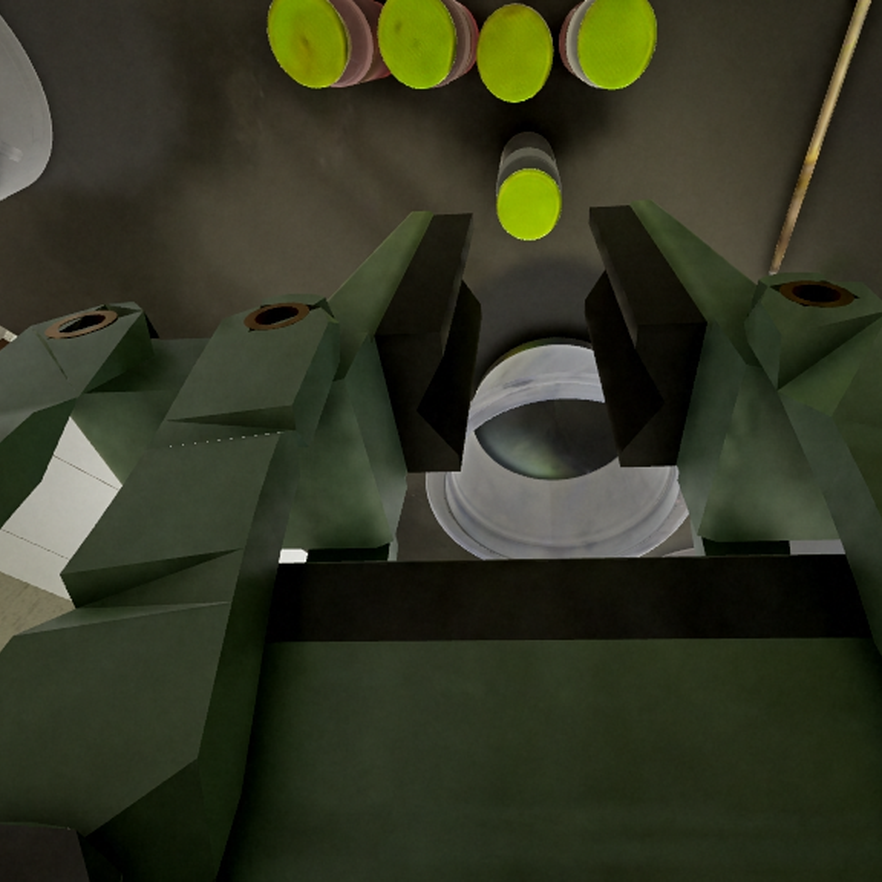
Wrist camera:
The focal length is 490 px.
[INFO] TCP lateral offset to the wooden skewer: 3.7 inches to the right.
[INFO] the spot at pixel column 800, row 40 left-right offset from the gripper axis: 3.2 inches to the right.
[INFO] end effector lateral offset to the spot at pixel column 167, row 311: 5.9 inches to the left.
[INFO] fingertip-to-spot at pixel column 856, row 137 distance: 5.7 inches.
